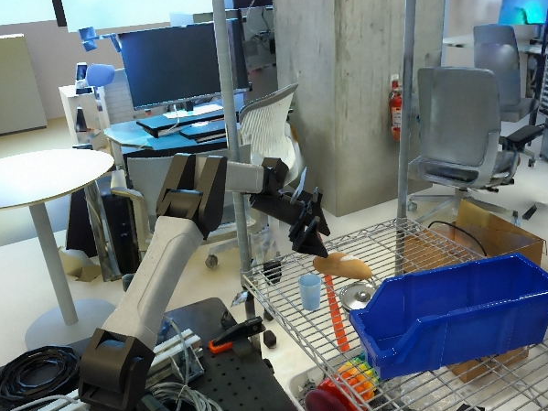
**Which is nearer to the camera, would you say: the spot at pixel (198,403) or the blue plastic bin located at (474,297)?**
spot at pixel (198,403)

**distance from camera to the spot at pixel (520,133), in m? Leave out the unit.**
2.446

**Find the distance between the office chair located at (461,149) and the camera. Answer in m. Leave out the unit.**
2.408

**Between the spot at pixel (48,339) and the spot at pixel (220,72), which is nearer the lens?**
spot at pixel (220,72)

**Estimate the distance between the camera and the bread loaf toy located at (355,271). Answer in m. Leave out the unit.**
1.139

**Estimate, in the real 3D scene, the distance from the office chair located at (461,149) to the bread loaf toy located at (355,271). Answer in m. Leave out the unit.**
1.519

